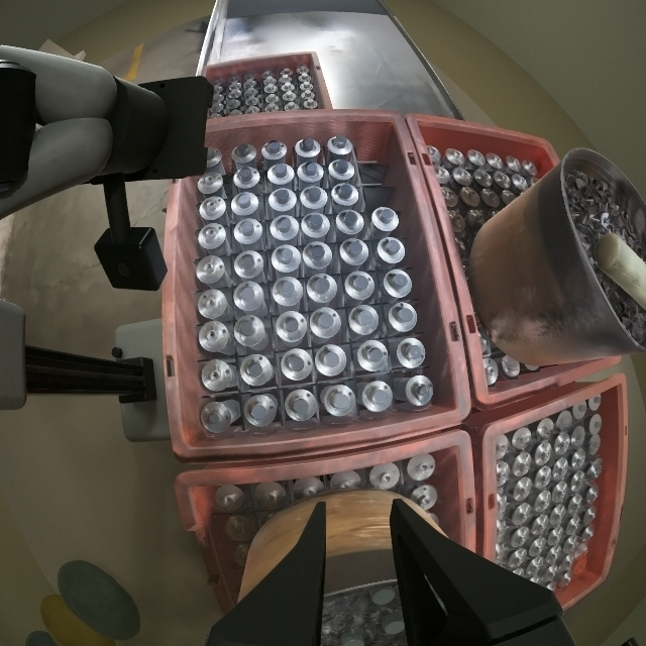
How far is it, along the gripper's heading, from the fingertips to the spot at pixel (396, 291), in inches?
9.9 in.

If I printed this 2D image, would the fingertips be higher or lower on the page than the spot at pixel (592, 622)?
Higher.

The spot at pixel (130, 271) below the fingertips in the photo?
No.

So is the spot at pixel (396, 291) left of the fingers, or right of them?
Right.

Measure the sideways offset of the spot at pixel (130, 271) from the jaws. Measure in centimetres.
Left by 14.0 cm.

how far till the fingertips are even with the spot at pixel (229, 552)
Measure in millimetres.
147 mm.

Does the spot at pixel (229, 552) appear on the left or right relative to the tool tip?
Left.

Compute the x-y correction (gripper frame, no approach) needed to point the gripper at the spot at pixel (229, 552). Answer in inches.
Left by 5.1 in and down by 9.8 in.

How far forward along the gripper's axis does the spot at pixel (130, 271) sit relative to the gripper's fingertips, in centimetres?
9.2 cm.

